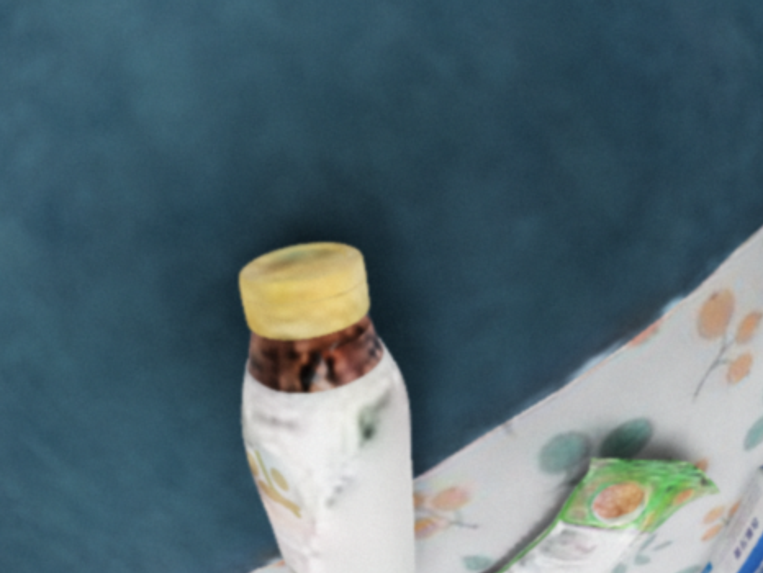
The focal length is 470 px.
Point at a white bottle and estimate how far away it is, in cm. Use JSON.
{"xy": [339, 397], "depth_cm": 13.8}
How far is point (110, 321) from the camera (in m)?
0.181
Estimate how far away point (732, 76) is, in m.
0.132
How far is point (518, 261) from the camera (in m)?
0.175
